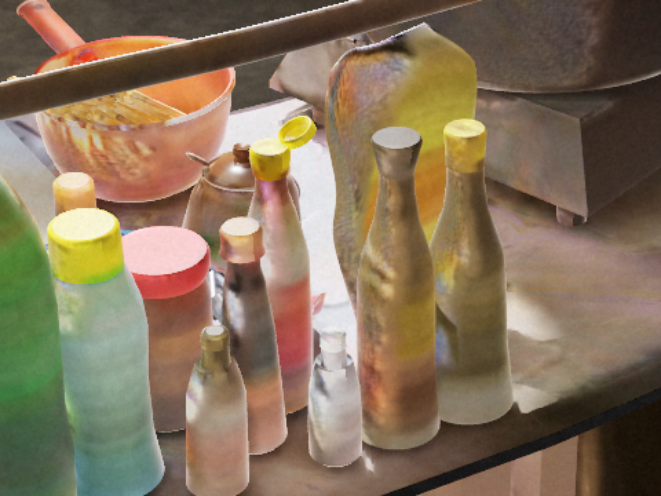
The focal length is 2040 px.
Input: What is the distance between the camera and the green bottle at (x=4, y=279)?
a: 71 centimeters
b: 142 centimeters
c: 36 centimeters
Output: b
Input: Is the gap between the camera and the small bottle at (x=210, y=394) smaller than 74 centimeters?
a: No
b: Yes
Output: a
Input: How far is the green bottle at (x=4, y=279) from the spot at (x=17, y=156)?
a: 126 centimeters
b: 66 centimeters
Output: b
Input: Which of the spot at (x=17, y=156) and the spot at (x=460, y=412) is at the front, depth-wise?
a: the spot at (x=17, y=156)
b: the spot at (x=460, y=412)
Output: b
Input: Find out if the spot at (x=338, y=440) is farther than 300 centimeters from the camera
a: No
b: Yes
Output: a
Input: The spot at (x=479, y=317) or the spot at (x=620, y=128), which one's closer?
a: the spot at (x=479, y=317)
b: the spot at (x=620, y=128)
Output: a
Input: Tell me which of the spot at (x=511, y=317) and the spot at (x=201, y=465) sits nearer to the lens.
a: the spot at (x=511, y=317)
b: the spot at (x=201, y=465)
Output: b
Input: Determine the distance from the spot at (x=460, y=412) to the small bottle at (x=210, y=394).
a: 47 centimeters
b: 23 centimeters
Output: b
